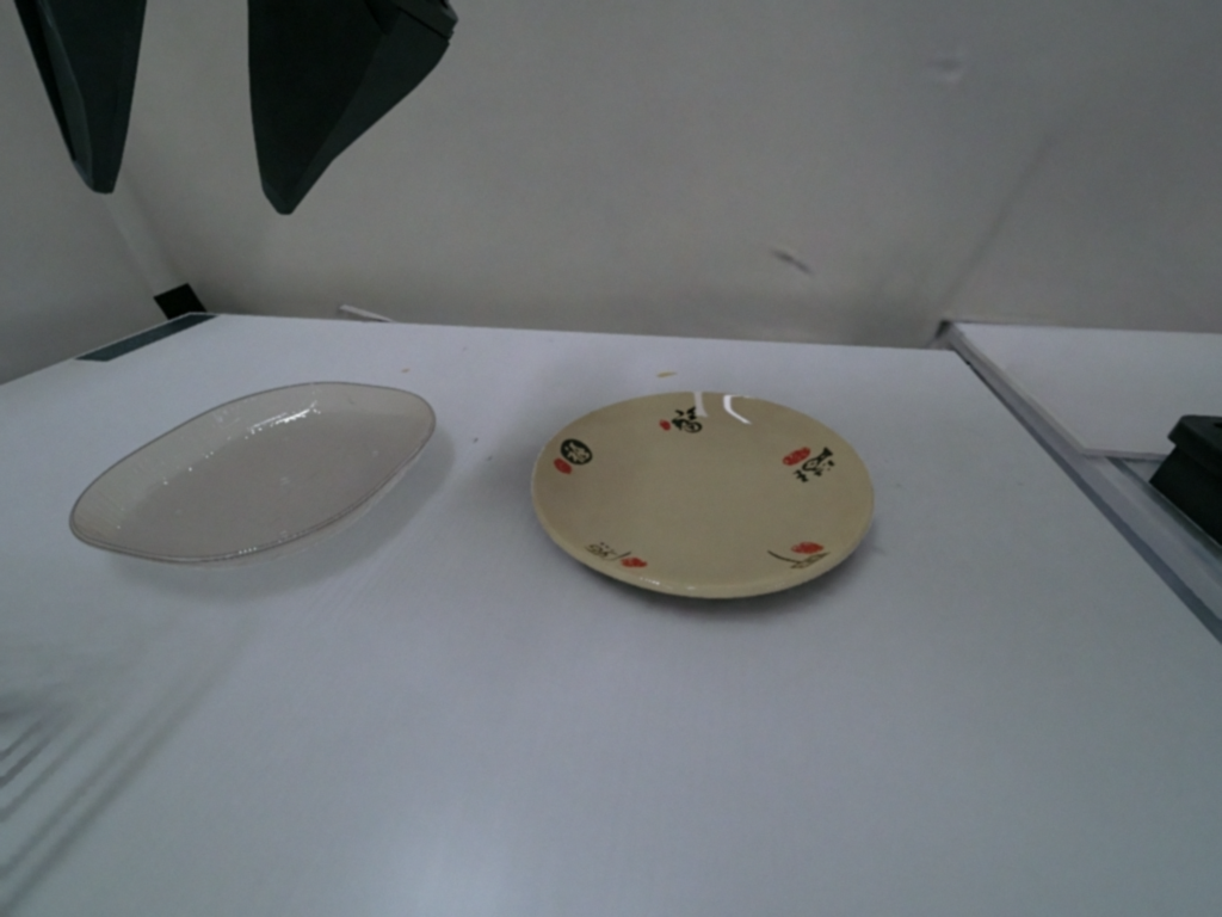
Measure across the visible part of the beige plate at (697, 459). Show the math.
True size ≈ 15.0 cm
Edge pixels: (532, 494), (874, 494)
Size in pixels = 874 - 532 = 342 px
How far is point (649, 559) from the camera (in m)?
0.206
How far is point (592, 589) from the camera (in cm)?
19.9
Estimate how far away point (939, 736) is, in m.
0.150
